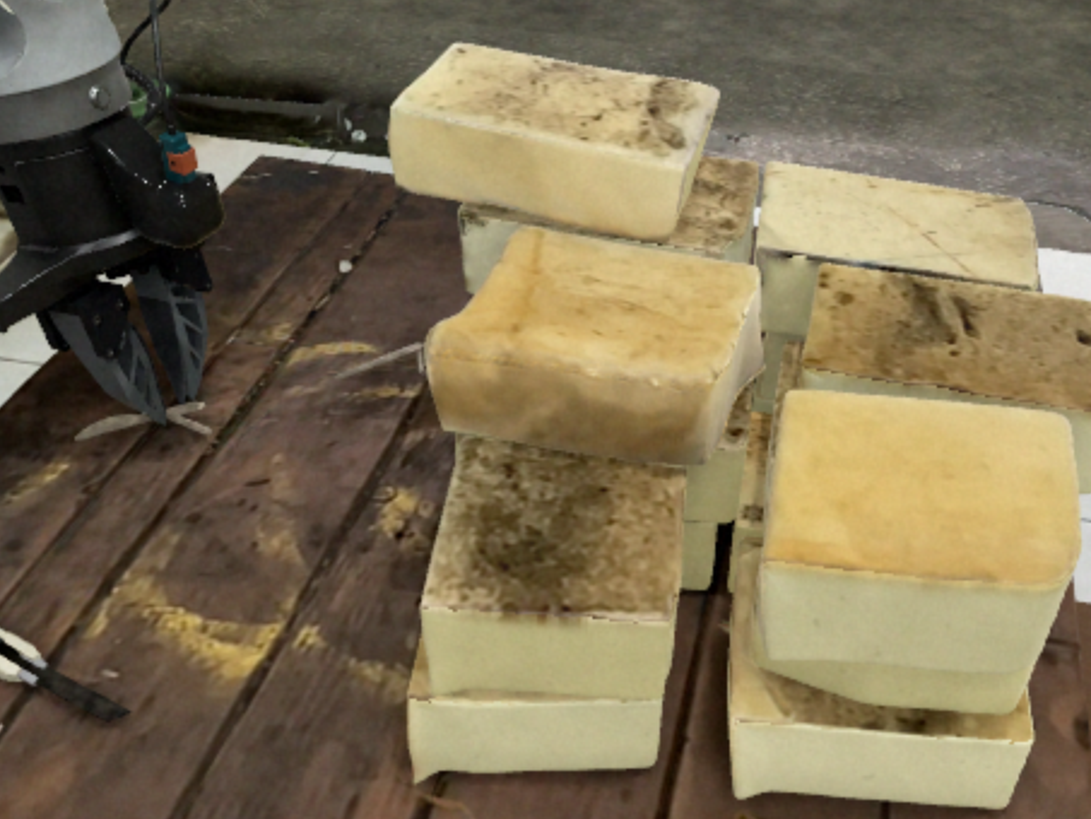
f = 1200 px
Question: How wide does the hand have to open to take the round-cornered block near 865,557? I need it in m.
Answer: 0.116

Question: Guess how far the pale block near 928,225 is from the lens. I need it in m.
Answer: 0.621

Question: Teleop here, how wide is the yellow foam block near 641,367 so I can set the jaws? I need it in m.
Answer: 0.153

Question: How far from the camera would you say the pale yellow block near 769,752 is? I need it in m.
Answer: 0.499

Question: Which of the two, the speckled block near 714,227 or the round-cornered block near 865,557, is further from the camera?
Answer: speckled block

